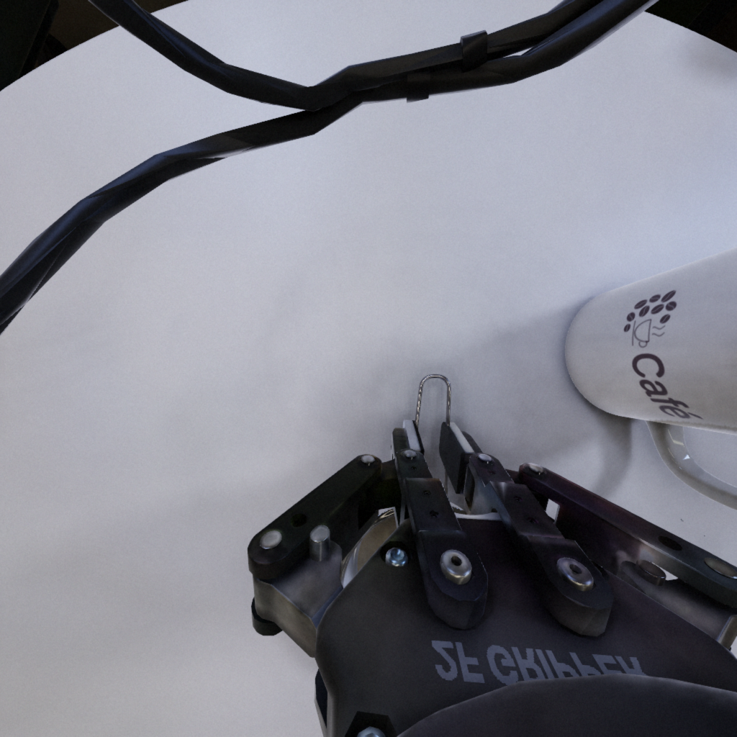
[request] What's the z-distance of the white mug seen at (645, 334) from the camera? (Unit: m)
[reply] 0.125
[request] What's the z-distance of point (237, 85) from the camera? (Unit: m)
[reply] 0.064
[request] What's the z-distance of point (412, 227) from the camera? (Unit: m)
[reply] 0.179
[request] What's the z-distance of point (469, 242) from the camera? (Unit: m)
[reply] 0.179
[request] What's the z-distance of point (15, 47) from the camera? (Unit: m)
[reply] 0.463
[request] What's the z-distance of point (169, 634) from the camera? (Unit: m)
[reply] 0.173
